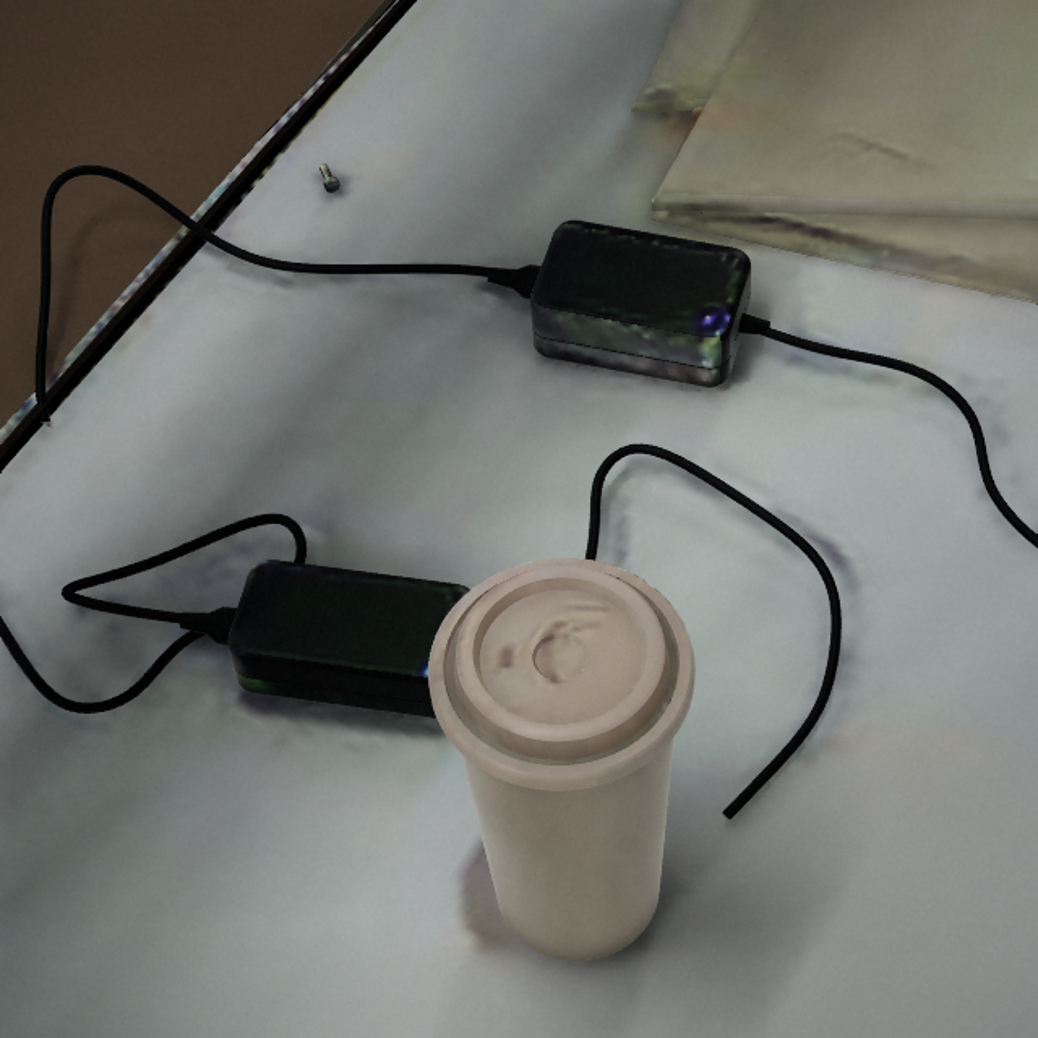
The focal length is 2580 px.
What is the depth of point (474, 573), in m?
1.032
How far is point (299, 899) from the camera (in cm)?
95.0
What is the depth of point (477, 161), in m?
1.166
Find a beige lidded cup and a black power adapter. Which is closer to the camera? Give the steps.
Beige lidded cup: at (571, 802), depth ≈ 82.2 cm
Black power adapter: at (339, 662), depth ≈ 97.4 cm
Depths: 82.2 < 97.4
Closer: beige lidded cup
